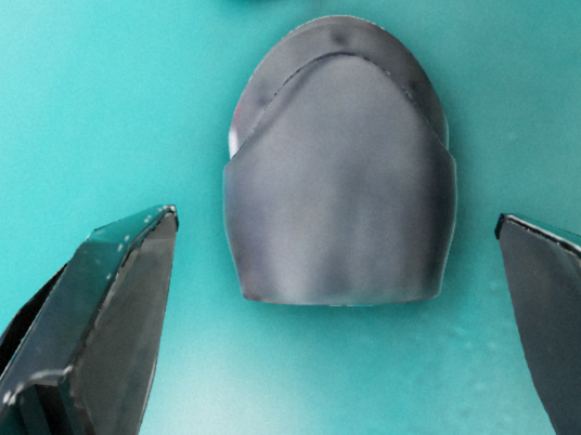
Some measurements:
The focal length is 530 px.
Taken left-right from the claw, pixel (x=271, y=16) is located 1.4 cm to the left.
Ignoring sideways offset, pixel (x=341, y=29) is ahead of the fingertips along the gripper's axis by 2.7 cm.
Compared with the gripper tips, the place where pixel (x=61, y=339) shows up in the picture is lower.
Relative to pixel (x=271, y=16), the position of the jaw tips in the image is lower.
